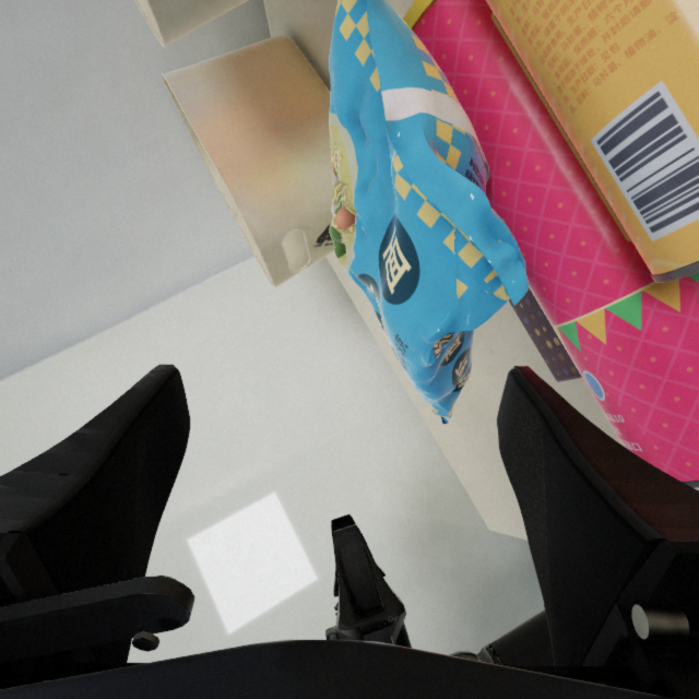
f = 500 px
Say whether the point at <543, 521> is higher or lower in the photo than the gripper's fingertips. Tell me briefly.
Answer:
In the photo, the point at <543, 521> appears lower than the gripper's fingertips.
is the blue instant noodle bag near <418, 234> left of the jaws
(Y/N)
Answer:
N
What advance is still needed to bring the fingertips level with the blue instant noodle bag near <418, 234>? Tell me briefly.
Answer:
About 1.8 inches.
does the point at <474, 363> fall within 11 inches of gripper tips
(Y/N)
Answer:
N
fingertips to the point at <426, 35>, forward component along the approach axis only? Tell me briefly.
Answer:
Still 4.5 inches.
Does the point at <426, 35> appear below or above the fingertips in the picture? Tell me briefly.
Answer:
In the picture, the point at <426, 35> is above the fingertips.
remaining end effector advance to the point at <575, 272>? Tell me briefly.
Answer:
2.3 inches along the approach axis.
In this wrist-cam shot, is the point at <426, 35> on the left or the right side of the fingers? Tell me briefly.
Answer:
That's right.
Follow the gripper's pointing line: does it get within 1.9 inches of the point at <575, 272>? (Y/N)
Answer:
N
